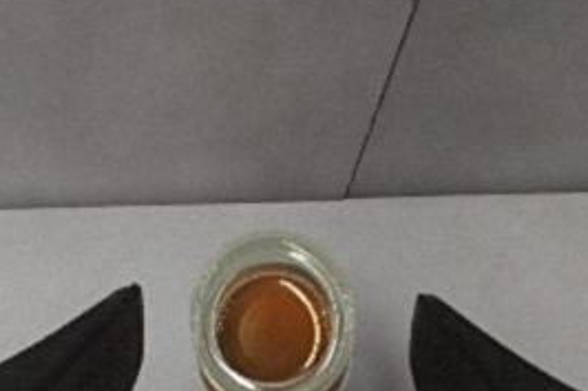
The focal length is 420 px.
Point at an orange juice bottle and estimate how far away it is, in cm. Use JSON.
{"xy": [306, 323], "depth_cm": 12.9}
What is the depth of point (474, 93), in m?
0.21
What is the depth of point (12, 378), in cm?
7.0
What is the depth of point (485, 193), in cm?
31.2
